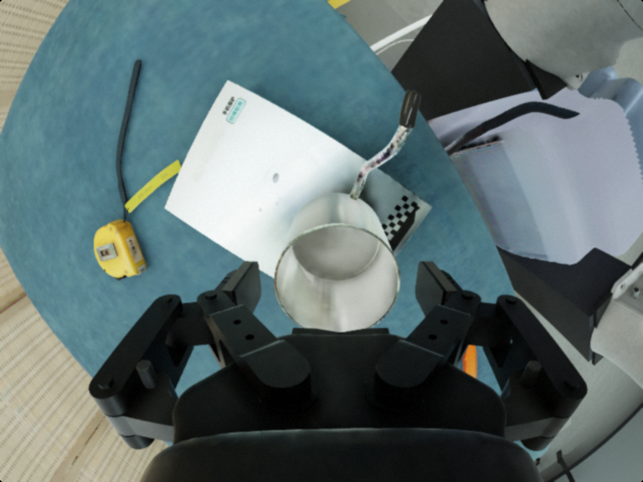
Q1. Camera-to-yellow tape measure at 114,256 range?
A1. 244 millimeters.

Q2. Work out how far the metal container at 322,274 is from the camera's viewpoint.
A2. 220 millimeters.

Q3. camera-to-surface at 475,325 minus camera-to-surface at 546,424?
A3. 48 millimeters.

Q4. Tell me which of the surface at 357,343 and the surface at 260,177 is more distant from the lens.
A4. The surface at 260,177.

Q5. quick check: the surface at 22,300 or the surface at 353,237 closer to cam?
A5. The surface at 353,237.

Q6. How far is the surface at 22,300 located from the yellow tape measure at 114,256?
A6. 729 millimeters.

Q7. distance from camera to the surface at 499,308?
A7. 89 millimeters.

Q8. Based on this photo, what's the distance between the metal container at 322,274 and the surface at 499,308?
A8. 147 millimeters.

